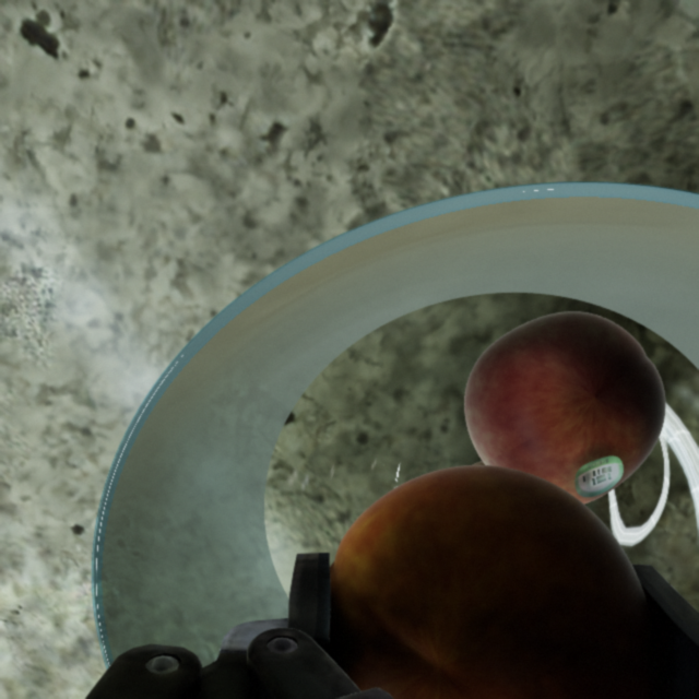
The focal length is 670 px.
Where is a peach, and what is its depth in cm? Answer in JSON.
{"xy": [608, 421], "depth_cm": 21.6}
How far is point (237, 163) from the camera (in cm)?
27.5
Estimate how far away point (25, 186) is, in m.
0.283
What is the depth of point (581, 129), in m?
0.264
